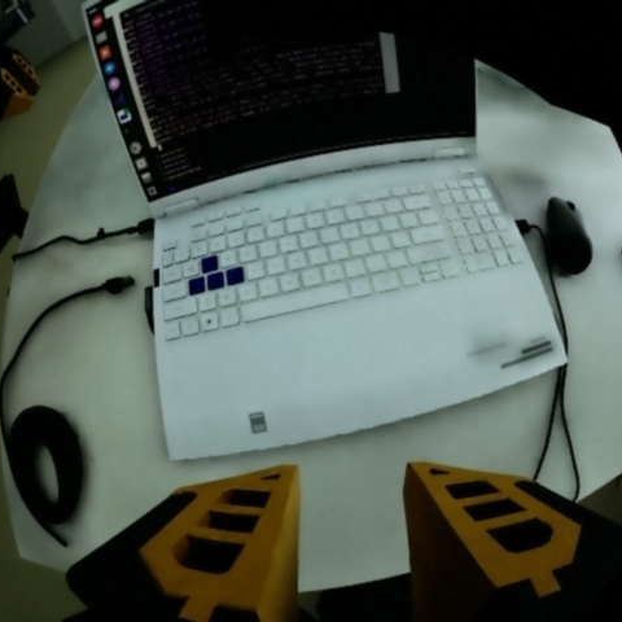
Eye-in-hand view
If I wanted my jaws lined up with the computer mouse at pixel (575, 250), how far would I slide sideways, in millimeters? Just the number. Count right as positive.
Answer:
+238
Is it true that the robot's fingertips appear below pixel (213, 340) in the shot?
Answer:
Yes.
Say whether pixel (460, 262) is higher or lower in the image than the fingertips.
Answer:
Higher.
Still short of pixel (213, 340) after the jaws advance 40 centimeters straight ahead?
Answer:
No.
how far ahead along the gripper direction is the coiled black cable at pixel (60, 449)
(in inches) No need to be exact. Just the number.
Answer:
4
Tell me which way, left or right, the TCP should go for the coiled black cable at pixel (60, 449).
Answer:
left
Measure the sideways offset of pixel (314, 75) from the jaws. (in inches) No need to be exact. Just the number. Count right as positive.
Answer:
-1
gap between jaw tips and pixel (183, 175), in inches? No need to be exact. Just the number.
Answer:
12
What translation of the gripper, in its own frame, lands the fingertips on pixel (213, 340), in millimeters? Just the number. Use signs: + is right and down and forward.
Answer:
(-105, +17, +171)
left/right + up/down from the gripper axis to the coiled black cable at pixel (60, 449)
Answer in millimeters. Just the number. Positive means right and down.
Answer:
(-279, +121)
